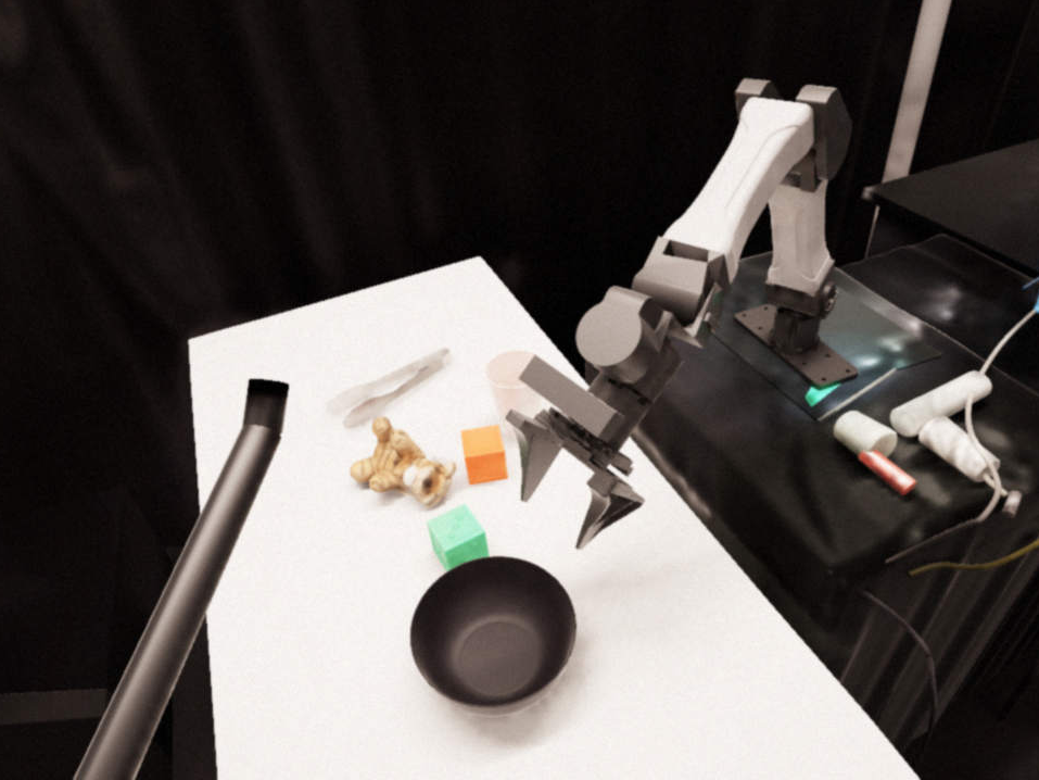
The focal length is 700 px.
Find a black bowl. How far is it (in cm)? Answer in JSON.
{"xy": [495, 643], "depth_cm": 76.7}
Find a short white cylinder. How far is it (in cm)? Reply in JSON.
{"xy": [871, 432], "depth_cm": 83.2}
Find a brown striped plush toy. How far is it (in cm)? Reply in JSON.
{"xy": [402, 460], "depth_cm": 95.0}
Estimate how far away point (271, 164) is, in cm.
141.9
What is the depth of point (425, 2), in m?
1.345
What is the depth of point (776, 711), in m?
0.686
